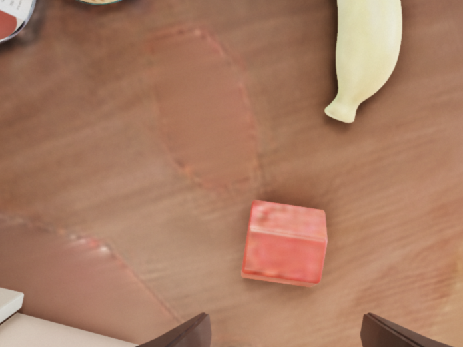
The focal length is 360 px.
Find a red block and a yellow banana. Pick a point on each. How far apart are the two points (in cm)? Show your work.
Red block: pixel (274, 230), depth ≈ 17.1 cm
Yellow banana: pixel (377, 8), depth ≈ 17.2 cm
Offset in the image plane ≈ 11.6 cm
Depth offset = 17.2 − 17.1 = 0.1 cm
Distance = √(offset in the image plane² + depth offset²) = √(11.6² + 0.1²) = 11.6 cm
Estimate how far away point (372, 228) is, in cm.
20.9
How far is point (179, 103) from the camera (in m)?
0.200
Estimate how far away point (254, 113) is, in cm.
20.1
